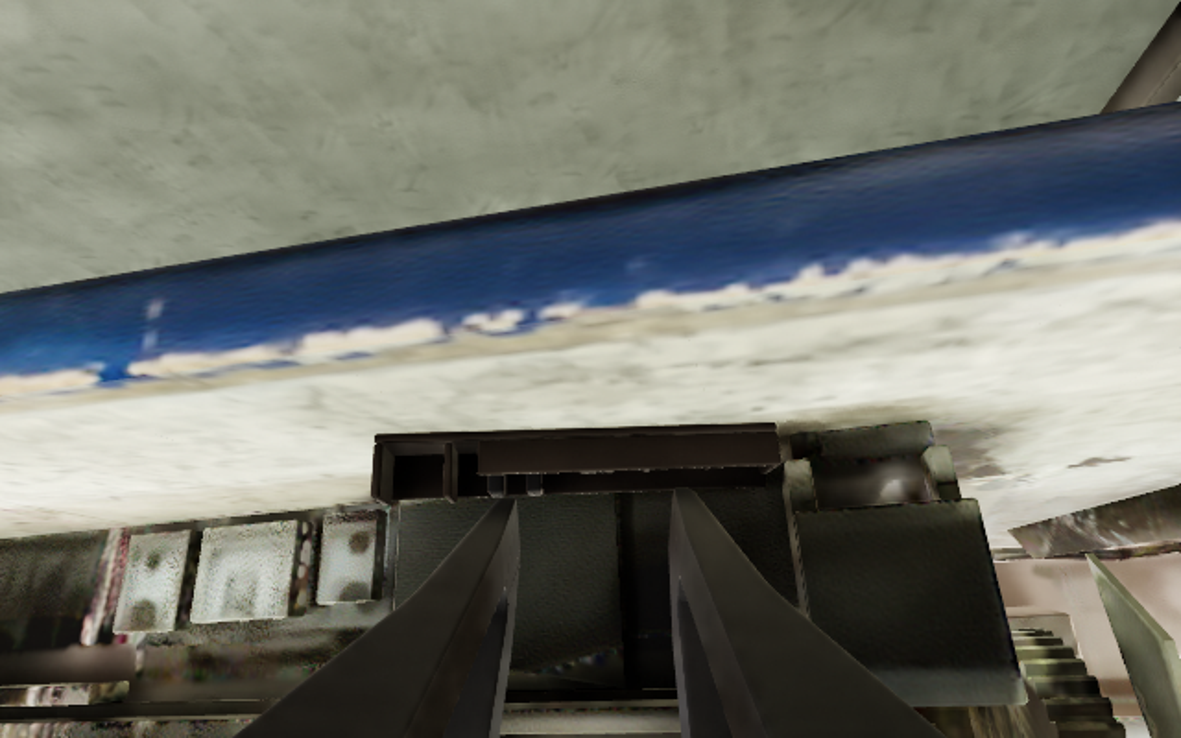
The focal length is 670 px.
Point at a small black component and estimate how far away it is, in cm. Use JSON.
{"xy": [580, 467], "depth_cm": 10.4}
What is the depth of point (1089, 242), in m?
0.060
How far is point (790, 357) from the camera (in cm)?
8.3
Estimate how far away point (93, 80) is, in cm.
15.6
